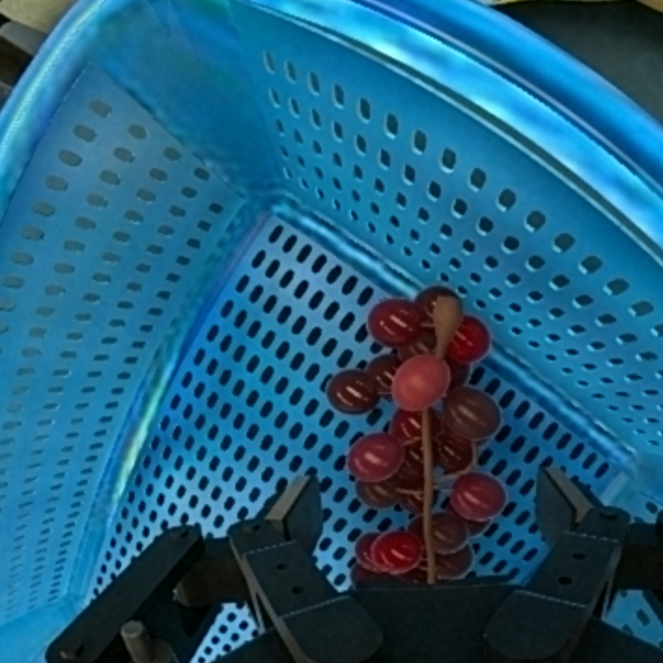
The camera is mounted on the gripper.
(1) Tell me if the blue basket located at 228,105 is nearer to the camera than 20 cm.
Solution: Yes
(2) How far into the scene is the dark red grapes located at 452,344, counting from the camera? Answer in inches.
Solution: Approx. 5.2 in
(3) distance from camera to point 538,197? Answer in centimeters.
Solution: Approx. 7.5 cm
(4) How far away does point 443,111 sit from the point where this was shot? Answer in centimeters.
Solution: Approx. 7.4 cm
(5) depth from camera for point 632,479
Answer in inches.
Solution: Approx. 5.6 in
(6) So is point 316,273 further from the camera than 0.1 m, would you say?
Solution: Yes
